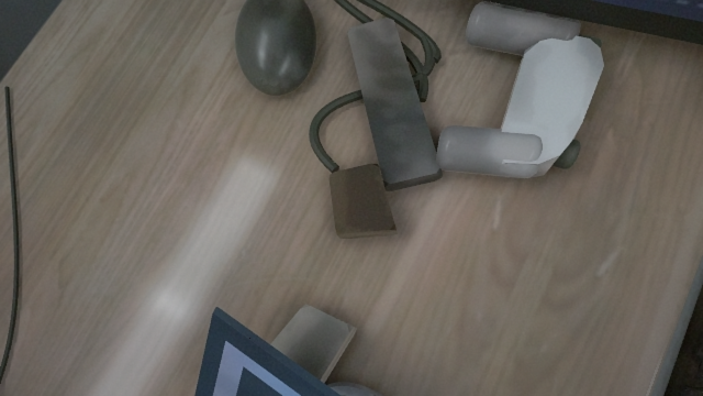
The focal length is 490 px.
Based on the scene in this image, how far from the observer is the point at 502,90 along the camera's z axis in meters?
0.426

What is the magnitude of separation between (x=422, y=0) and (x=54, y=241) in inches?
16.04

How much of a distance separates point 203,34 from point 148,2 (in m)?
0.079

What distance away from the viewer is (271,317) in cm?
39.6

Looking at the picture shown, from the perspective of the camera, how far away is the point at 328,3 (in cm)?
47.7

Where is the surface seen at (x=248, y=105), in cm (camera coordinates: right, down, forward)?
(-9.6, -8.7, 45.7)

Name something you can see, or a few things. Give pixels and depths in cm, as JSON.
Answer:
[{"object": "white game controller", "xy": [549, 51], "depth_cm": 39.1}, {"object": "grey rectangular block", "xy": [392, 73], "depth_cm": 42.2}, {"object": "dark brown block", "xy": [354, 216], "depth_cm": 38.4}, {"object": "dark grey computer mouse", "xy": [269, 65], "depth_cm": 42.9}]

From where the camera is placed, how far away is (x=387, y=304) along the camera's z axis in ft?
1.268

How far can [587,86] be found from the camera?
378 mm

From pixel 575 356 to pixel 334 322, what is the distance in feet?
0.584

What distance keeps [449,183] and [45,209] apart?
37.1 cm

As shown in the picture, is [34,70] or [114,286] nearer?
[114,286]

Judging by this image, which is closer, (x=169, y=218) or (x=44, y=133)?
(x=169, y=218)

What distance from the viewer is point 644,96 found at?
0.407 meters

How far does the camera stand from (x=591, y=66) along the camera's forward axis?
383 millimetres

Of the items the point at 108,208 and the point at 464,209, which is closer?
the point at 464,209

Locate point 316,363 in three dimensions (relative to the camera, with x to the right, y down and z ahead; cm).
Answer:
(-2.5, 11.9, 35.1)

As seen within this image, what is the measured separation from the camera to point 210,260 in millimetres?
418
